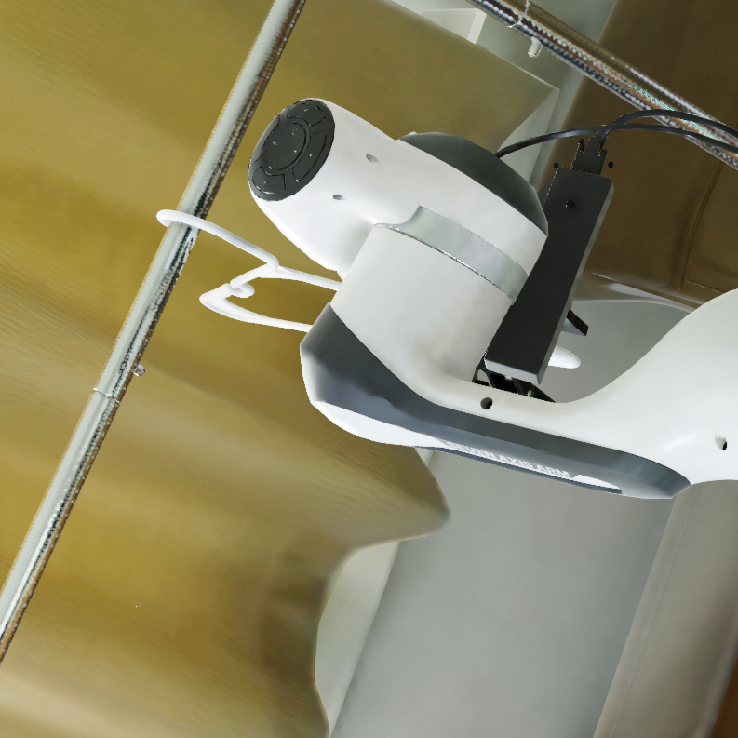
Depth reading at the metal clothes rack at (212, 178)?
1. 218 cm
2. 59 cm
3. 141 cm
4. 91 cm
1
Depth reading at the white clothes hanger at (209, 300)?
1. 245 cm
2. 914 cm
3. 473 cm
1
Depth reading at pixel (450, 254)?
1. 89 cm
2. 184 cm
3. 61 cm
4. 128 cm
2
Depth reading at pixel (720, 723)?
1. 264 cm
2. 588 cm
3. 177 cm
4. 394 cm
4
